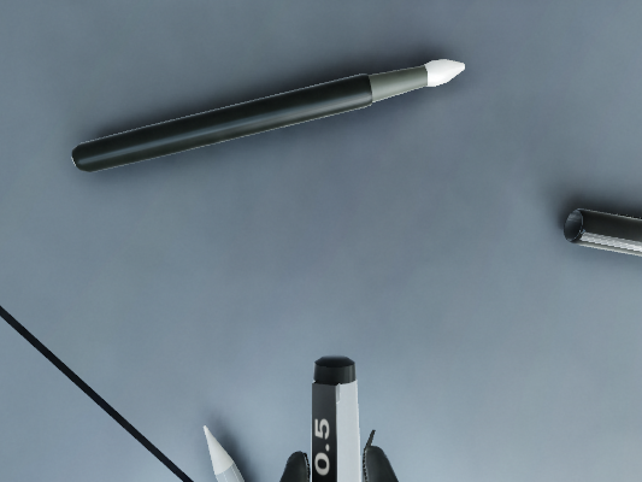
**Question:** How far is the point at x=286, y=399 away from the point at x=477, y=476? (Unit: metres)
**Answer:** About 0.069 m, straight-line.

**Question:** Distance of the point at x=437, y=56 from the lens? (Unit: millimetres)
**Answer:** Estimated at 140 mm.

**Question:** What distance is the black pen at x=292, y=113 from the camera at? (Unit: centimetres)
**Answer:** The depth is 13.2 cm.

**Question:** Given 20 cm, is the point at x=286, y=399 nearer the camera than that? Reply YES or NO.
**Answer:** YES

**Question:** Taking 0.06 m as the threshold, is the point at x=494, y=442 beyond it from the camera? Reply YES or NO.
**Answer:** YES

